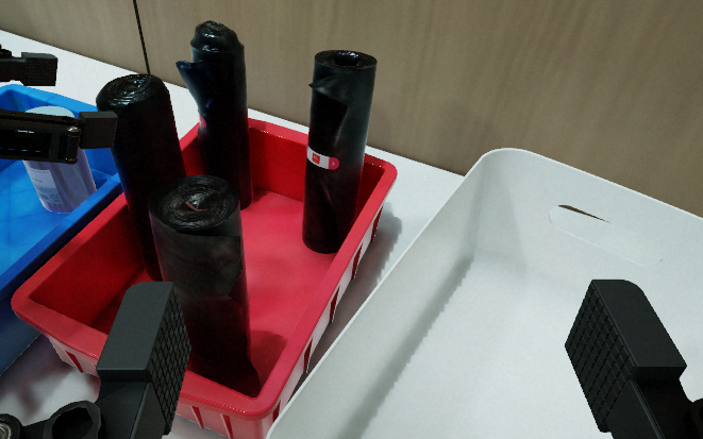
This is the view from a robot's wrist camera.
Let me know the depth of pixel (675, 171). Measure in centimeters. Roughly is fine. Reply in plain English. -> Pixel (675, 171) has a depth from the camera of 48 cm.
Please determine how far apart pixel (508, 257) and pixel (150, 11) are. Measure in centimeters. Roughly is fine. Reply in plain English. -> In the real scene, pixel (508, 257) and pixel (150, 11) are separated by 46 cm, point to point.
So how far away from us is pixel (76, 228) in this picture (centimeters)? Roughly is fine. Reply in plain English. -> From the lens, pixel (76, 228) is about 38 cm away.
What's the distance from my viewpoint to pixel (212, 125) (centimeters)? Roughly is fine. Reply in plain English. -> From where the picture was taken, pixel (212, 125) is about 43 cm away.
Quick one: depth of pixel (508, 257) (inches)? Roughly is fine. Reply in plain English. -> Pixel (508, 257) sits 18 in from the camera.
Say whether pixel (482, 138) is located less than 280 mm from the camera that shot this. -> no
